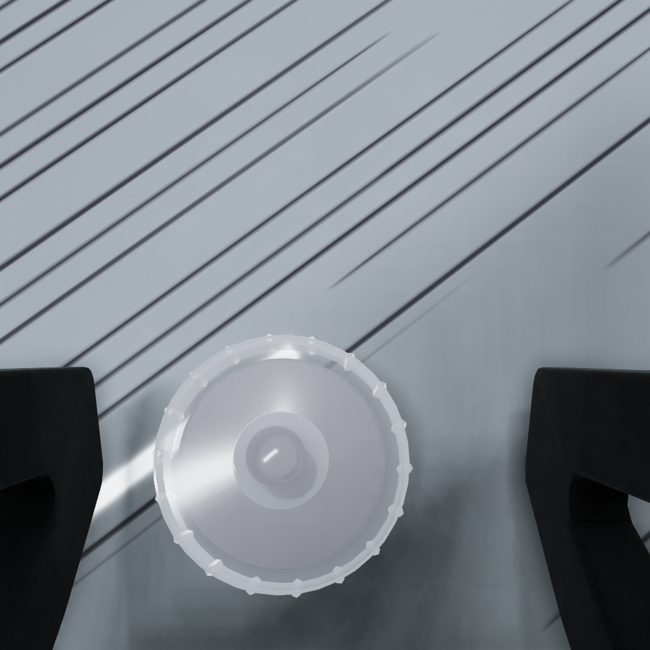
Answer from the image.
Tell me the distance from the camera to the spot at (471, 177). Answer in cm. 11 centimetres
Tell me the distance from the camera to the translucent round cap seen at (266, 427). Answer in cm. 7 centimetres
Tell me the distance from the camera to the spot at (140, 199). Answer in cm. 10 centimetres
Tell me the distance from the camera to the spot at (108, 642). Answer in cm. 9 centimetres
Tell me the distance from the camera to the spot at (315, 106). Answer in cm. 11 centimetres
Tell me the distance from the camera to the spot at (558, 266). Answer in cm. 10 centimetres
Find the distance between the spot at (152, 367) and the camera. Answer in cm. 10 centimetres
